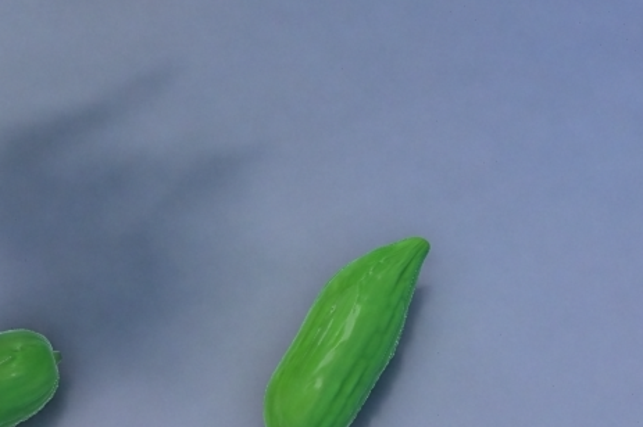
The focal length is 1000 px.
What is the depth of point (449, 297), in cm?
55.5
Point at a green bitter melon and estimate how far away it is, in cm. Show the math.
Position in the image: (320, 355)
Endpoints: (305, 318), (385, 365)
Size in the image = √((385 - 305)² + (365 - 318)²) = 93 px
Actual size ≈ 4.7 cm
Distance = focal length × actual size / size in the image = 1000 × 4.7 / 93 = 50.5 cm
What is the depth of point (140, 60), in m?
0.610
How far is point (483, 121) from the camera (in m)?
0.596
